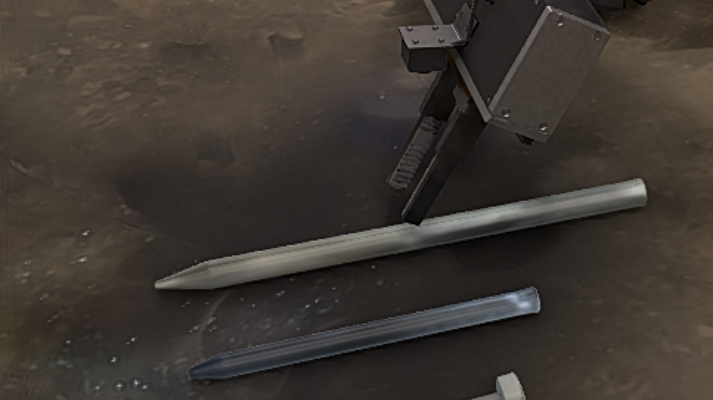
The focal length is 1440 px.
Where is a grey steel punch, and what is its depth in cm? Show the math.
Location: (598, 200)
Edges: (155, 285), (646, 191)
Size in pixels = √((646 - 155)² + (285 - 191)²) = 500 px
Physical size ≈ 32.9 cm
Depth = focal length × physical size / size in pixels = 1440 × 32.9 / 500 = 94.8 cm
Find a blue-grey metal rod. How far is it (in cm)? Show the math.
Location: (332, 344)
Edges: (189, 373), (538, 298)
Size in pixels = √((538 - 189)² + (373 - 298)²) = 357 px
Physical size ≈ 21.6 cm
Depth = focal length × physical size / size in pixels = 1440 × 21.6 / 357 = 87.1 cm
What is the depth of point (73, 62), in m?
1.166
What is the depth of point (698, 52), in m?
1.145
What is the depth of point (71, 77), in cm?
114.7
